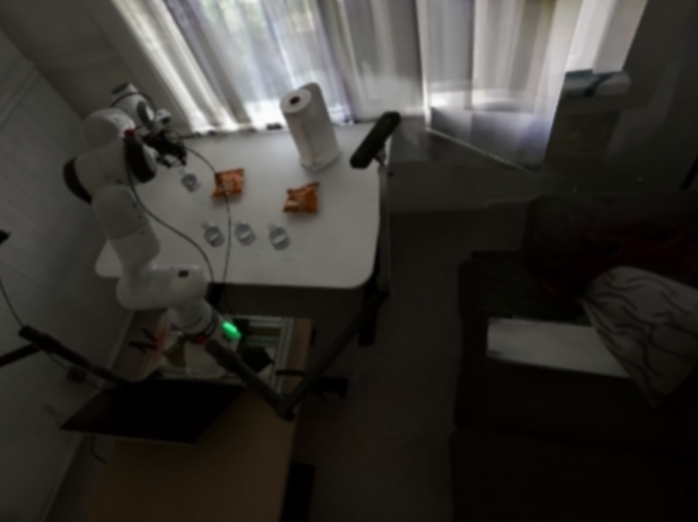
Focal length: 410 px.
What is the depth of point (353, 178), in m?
1.621
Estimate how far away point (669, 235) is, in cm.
128.8
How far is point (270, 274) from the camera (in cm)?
149.6
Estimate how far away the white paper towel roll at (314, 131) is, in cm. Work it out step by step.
Real size ≈ 30.4 cm
Edge pixels: (296, 89), (328, 163)
Size in pixels = √((328 − 296)² + (163 − 89)²) = 81 px
Depth = focal length × real size ÷ size in pixels = 410 × 30.4 ÷ 81 = 153.9 cm
